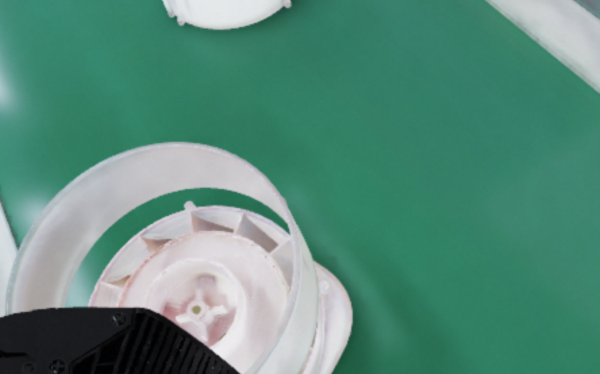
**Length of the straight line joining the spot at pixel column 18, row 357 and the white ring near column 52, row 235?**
8.2cm.

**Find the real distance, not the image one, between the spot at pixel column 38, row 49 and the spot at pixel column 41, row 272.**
28.6cm.

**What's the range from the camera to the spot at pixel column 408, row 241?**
32.2cm.

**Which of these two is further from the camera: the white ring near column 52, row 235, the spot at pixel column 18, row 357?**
The white ring near column 52, row 235.

